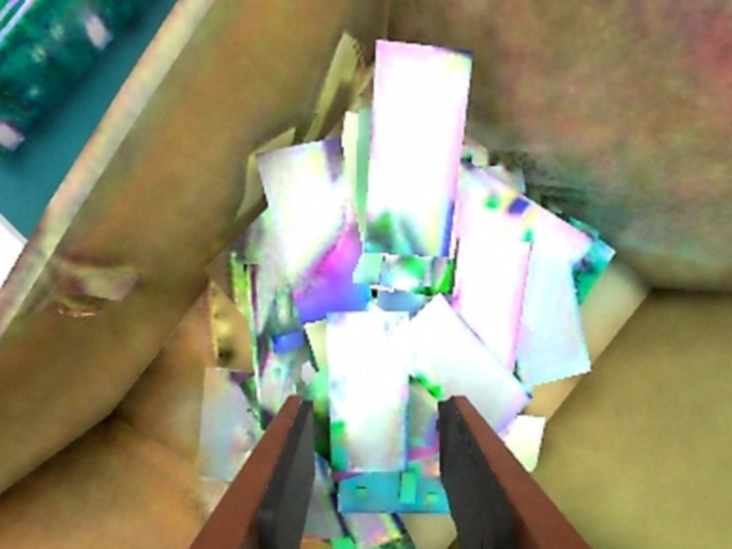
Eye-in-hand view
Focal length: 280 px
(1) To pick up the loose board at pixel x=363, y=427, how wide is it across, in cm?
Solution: 2.7
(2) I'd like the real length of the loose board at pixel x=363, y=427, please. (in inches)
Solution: 2.3
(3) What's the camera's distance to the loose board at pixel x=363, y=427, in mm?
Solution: 98
